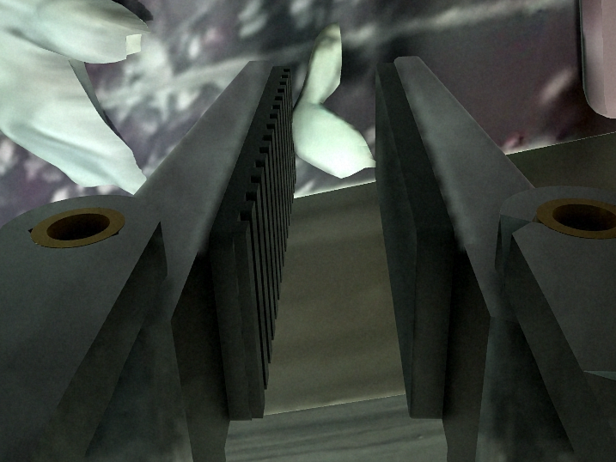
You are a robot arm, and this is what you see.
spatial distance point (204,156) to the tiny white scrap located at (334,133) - 4.5 cm.
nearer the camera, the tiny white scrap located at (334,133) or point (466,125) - Point (466,125).
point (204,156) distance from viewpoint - 6.8 cm.
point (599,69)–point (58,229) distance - 10.2 cm.
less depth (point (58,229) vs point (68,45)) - Point (58,229).
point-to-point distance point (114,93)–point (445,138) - 8.4 cm.
